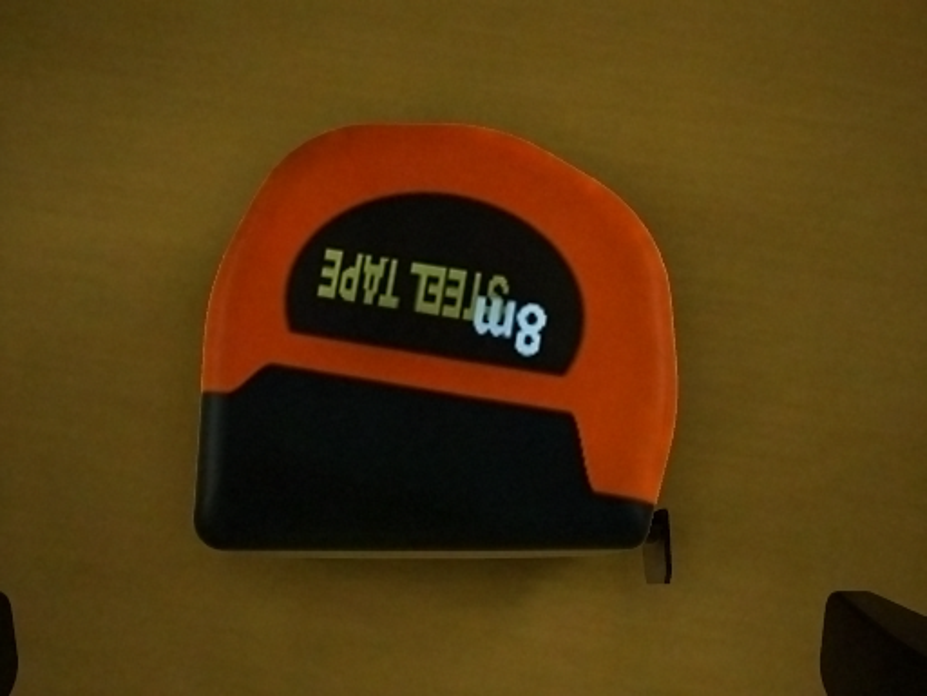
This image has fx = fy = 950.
### To point my fingers straight at the spot at (x=191, y=287), up or down in my image?
up

### Range to the spot at (x=705, y=140) (mm)? Don't use digits.
two hundred fifteen millimetres

### Along the approach vector, what's the offset from the TCP to the spot at (x=191, y=287) (mm)? Don't use digits.
one hundred thirteen millimetres

### how far sideways is the spot at (x=705, y=140) from the tool tip
I need it in mm. Don't use digits.
right fifty-nine millimetres

### Vertical misalignment, gripper frame, to the spot at (x=46, y=160): how much and which way (mm)? Don't use digits.
up forty-three millimetres

### How far must I push the gripper forward so the fingertips line up with the spot at (x=46, y=160) (mm)? Don't use digits.
one hundred twenty-seven millimetres

